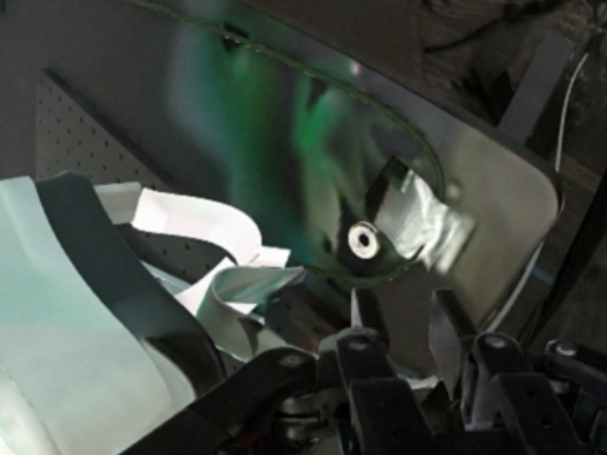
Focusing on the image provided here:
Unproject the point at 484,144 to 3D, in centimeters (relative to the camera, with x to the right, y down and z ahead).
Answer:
(8.6, -4.0, 22.4)

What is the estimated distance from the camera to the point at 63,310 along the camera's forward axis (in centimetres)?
18.4

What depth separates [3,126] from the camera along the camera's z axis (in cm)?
63.9

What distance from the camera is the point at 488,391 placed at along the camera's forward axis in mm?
103

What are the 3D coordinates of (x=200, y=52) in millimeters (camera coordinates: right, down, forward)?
(-72, -122, 326)

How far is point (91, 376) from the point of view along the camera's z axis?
6.74 inches

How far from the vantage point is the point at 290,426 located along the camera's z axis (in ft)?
0.37

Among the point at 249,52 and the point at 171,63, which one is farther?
the point at 171,63

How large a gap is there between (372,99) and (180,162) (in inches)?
7.25

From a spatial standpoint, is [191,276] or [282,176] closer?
[282,176]

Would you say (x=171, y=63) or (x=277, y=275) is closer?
(x=277, y=275)

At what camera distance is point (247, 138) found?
0.32 m

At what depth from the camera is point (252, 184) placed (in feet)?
1.09

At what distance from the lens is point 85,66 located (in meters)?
0.43

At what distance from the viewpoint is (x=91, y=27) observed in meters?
0.41

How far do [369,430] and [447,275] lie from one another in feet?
0.64

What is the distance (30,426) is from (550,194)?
0.24 meters

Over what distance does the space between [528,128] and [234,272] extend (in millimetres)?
862

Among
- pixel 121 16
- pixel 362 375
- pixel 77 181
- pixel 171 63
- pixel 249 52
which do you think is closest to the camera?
pixel 362 375

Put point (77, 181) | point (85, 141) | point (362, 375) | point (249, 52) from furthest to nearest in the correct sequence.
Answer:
point (85, 141) > point (249, 52) > point (77, 181) > point (362, 375)

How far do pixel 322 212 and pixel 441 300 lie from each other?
0.515ft

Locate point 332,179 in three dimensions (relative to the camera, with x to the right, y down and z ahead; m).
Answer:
(0.017, -0.028, 0.289)
